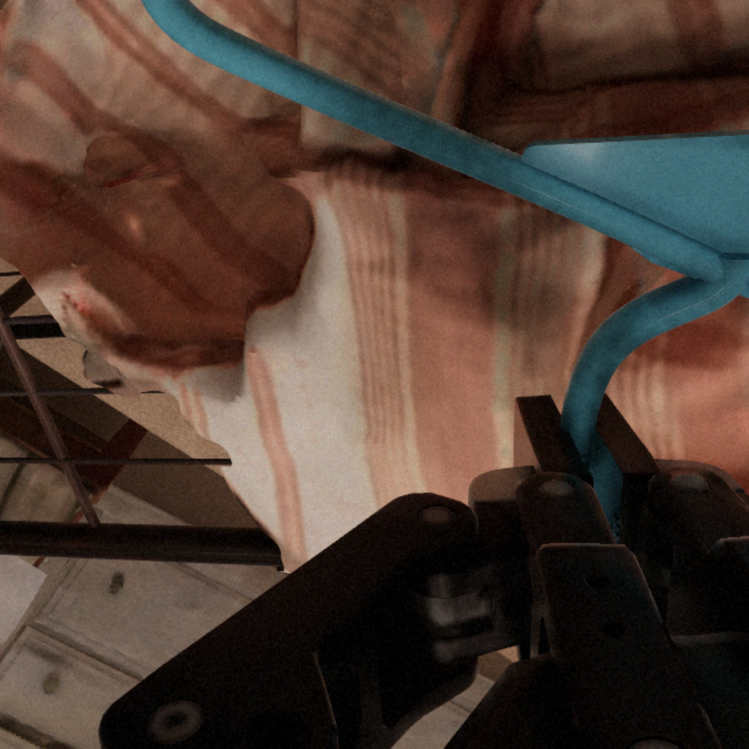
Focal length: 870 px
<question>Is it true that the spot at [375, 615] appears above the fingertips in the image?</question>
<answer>No.</answer>
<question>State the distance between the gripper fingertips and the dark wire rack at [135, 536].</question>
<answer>Roughly 21.2 cm.</answer>
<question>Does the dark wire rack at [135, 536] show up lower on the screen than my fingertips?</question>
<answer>Yes.</answer>
